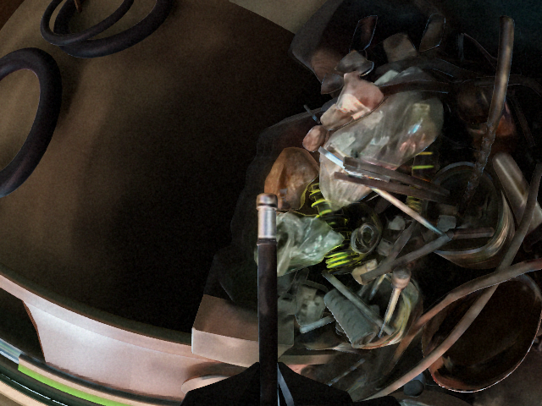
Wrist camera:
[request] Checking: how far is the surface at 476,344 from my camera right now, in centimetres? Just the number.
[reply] 23.0
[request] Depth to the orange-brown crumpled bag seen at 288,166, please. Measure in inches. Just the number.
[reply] 17.1
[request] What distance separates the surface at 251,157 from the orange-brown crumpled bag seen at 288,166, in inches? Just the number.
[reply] 15.1
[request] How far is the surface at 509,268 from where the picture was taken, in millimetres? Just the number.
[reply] 189
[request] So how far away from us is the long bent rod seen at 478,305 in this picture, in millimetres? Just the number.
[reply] 208
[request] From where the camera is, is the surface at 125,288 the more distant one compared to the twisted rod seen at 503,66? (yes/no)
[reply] Yes.
